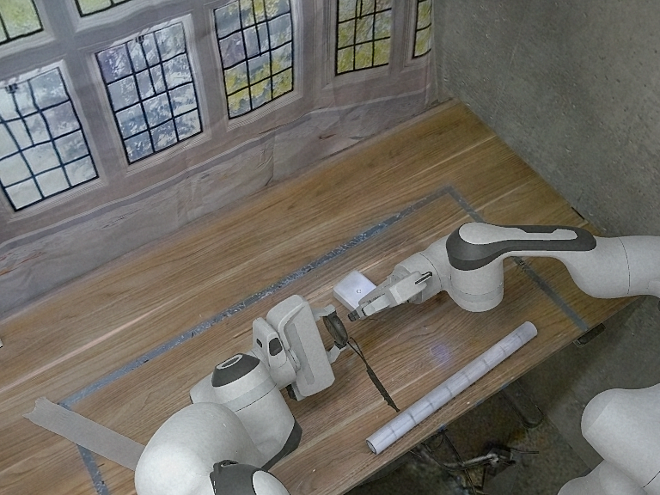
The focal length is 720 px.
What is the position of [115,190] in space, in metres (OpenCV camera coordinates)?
(-0.448, -0.119, 1.494)

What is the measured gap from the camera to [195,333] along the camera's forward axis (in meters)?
1.580

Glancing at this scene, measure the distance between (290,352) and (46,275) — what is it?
0.670 meters

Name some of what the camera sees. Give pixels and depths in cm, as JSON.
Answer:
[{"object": "light grey strip", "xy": [50, 412], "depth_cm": 147.4}, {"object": "black stopwatch", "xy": [336, 325], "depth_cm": 129.4}]

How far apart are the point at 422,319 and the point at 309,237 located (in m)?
0.339

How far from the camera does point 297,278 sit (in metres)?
1.663

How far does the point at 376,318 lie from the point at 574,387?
877 millimetres

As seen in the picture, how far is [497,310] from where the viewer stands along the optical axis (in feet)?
5.318

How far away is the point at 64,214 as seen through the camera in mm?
1472

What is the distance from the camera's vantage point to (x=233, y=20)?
1.373m

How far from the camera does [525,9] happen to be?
5.331 feet

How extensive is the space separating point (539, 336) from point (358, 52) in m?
0.762

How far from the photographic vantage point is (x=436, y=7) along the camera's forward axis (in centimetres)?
190.8

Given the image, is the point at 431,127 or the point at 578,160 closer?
the point at 578,160

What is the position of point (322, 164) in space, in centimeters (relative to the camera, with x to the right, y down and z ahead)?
(-1.9, -21.6, 186.2)

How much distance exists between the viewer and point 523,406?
7.793 ft

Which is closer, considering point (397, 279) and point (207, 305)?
point (397, 279)

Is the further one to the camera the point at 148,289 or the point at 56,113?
the point at 148,289
